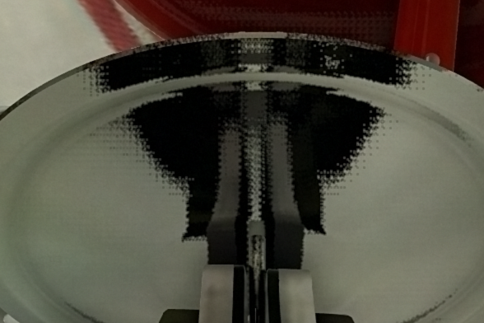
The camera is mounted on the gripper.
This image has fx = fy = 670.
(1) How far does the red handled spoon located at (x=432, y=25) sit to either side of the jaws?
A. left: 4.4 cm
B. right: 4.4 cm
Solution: B
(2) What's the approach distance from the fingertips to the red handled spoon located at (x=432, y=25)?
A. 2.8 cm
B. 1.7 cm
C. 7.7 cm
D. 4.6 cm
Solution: C
